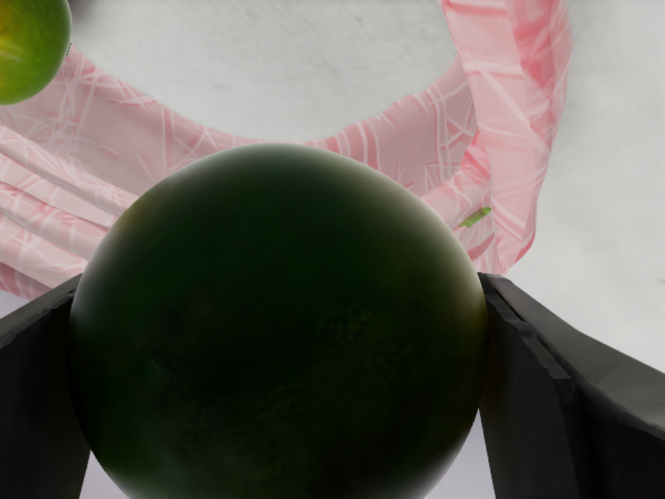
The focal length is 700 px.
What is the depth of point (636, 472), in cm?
7.3
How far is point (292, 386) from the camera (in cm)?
9.5
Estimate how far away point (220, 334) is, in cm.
9.5
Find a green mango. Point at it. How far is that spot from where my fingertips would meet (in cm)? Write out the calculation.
Where the fingertips would meet: pixel (290, 267), depth ≈ 14.2 cm
Green mango: pixel (257, 359), depth ≈ 9.5 cm
Forward = object depth − fingertip depth = 9.5 − 14.2 = -4.7 cm
Right of the fingertips ≈ -0.2 cm
Down from the fingertips ≈ 1.1 cm
Total distance = √(forward² + right² + down²) = √((-4.7)² + (-0.2)² + 1.1²) = 4.8 cm
